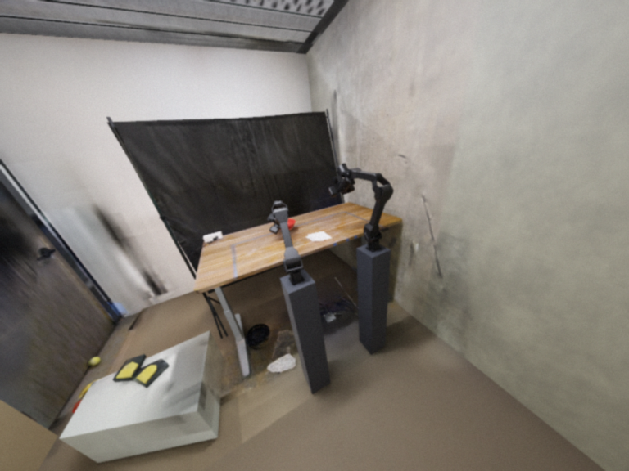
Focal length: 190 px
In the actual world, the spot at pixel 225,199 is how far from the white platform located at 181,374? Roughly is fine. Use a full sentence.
The segment joining the spot at pixel 225,199 and the white platform located at 181,374 has a length of 1.2 metres.

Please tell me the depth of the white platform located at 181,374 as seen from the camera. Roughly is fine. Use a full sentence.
The white platform located at 181,374 lies at roughly 1.1 metres from the camera.

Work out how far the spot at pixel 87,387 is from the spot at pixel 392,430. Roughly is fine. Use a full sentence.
A straight line from the spot at pixel 87,387 to the spot at pixel 392,430 would be 2.2 metres long.

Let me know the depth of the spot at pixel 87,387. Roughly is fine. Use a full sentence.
Along the camera's viewing axis, the spot at pixel 87,387 is 1.4 metres out.

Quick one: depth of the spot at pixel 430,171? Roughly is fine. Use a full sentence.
The spot at pixel 430,171 has a depth from the camera of 1.2 metres.

